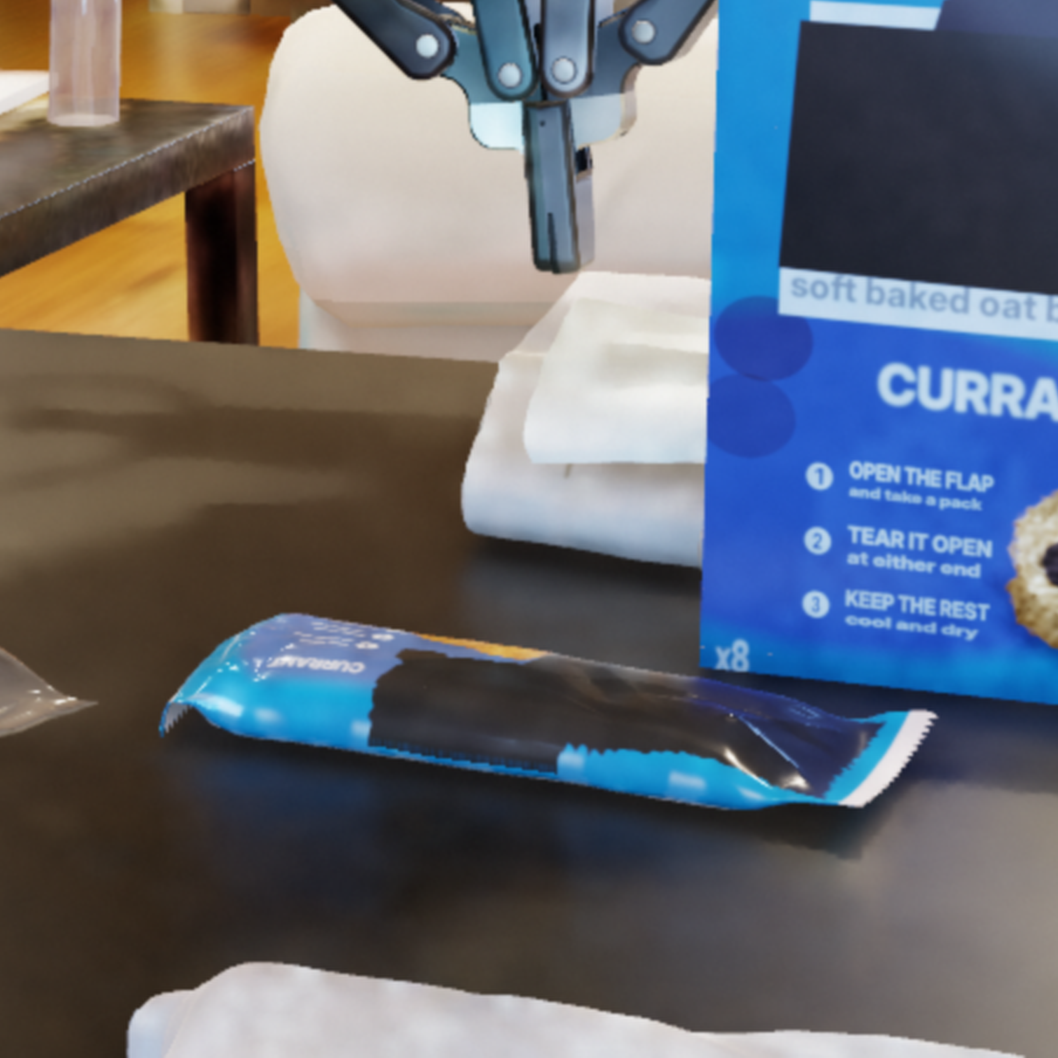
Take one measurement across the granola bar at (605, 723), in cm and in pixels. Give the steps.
Real size ≈ 13.1 cm
Opposite edges: (194, 670), (903, 762)
Size in pixels = √((903 − 194)² + (762 − 670)²) = 715 px
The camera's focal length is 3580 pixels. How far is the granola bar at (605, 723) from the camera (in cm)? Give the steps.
Distance = focal length × real size ÷ size in pixels = 3580 × 13.1 ÷ 715 = 65.6 cm
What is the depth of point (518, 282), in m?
2.212
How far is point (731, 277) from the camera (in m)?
0.684
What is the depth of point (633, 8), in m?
0.775
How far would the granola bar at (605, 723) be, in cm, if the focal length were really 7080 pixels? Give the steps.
Distance = focal length × real size ÷ size in pixels = 7080 × 13.1 ÷ 715 = 129.7 cm
